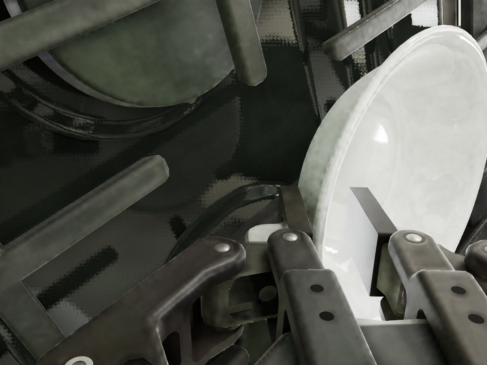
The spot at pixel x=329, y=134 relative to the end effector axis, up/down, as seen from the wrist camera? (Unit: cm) 2.7 cm up
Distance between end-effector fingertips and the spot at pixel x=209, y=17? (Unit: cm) approximately 8.7 cm
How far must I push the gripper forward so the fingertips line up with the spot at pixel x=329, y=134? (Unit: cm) approximately 0.7 cm
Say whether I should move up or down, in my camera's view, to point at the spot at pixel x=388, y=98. up
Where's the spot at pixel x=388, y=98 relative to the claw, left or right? right
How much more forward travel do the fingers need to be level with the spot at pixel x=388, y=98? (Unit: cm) approximately 6.2 cm
